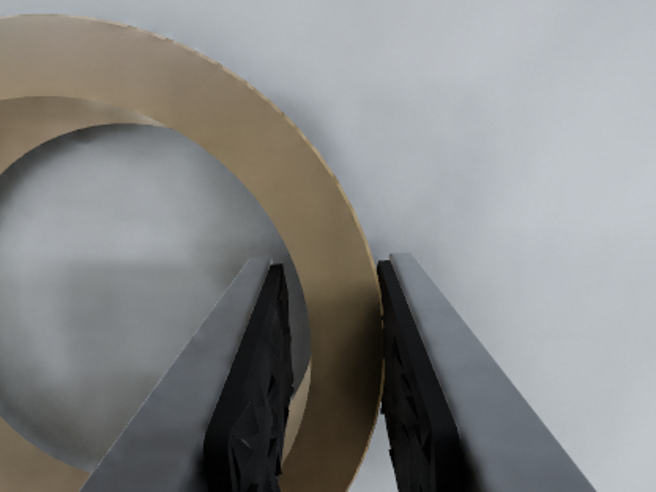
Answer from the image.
Input: I'm wondering how far the surface at (x=603, y=152) is from the surface at (x=160, y=216).
Options: 6.4 inches | 10.4 inches | 2.4 inches | 3.9 inches
Output: 3.9 inches
Input: I'm wondering how far the surface at (x=581, y=141) is from the surface at (x=314, y=82).
Options: 1.2 inches | 2.4 inches
Output: 2.4 inches
Input: I'm wondering how far the surface at (x=612, y=383) is from the surface at (x=212, y=180).
Options: 0.6 inches | 1.1 inches | 2.1 inches | 4.1 inches
Output: 4.1 inches
Input: Distance of the surface at (x=0, y=339) from camera < 7 inches?
Options: Yes | No
Output: Yes
Input: How far back from the lens is the surface at (x=212, y=180)?
Options: 1.9 inches | 8.5 inches | 4.0 inches | 18.0 inches
Output: 4.0 inches
Input: distance camera the surface at (x=160, y=216)
Options: 1.9 inches | 4.0 inches
Output: 4.0 inches
